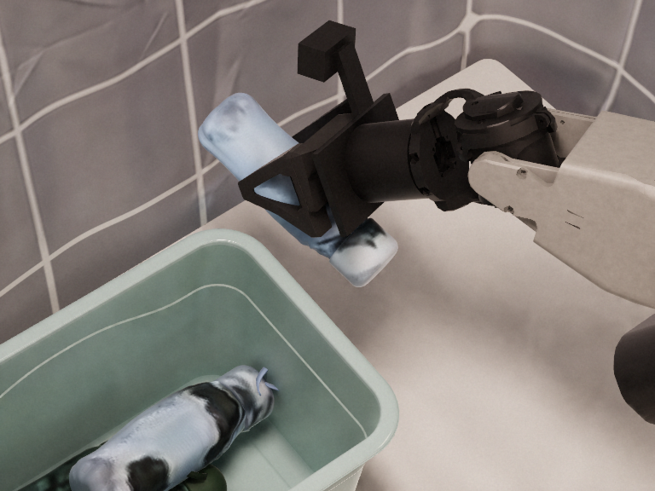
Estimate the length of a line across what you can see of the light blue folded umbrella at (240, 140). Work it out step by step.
True span ≈ 5.0 cm
Edges: (220, 161), (267, 114)
Span in pixels = √((267 - 220)² + (161 - 114)²) = 66 px
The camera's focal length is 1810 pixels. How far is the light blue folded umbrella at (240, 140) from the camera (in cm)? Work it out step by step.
Distance from the camera = focal length × true span / span in pixels = 1810 × 5.0 / 66 = 137.1 cm
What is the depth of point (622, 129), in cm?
121.0
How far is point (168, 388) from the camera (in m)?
1.43
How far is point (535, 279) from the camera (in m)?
1.54
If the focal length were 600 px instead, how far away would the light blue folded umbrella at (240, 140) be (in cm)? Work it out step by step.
Distance from the camera = focal length × true span / span in pixels = 600 × 5.0 / 66 = 45.5 cm
